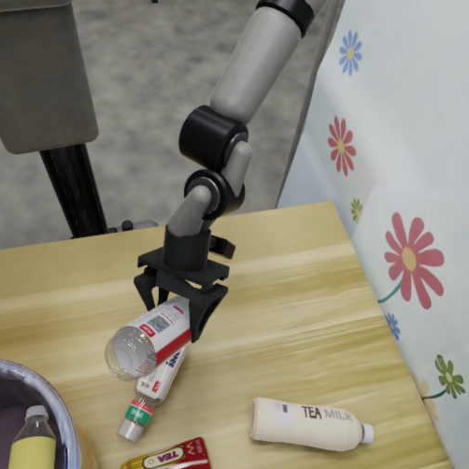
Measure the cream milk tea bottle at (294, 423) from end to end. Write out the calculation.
Real size ≈ 19.2 cm
Endpoints: (250, 417), (364, 433)
Size in the image = sqrt((364 - 250)^2 + (433 - 417)^2) = 115 px
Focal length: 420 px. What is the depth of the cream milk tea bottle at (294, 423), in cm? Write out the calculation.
Distance from the camera = focal length * real size / size in the image = 420 * 19.2 / 115 = 70.1 cm
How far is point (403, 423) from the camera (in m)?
0.761
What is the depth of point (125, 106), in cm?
220.5
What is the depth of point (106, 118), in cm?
214.4
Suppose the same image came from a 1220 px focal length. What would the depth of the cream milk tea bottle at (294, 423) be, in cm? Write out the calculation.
Distance from the camera = focal length * real size / size in the image = 1220 * 19.2 / 115 = 203.7 cm
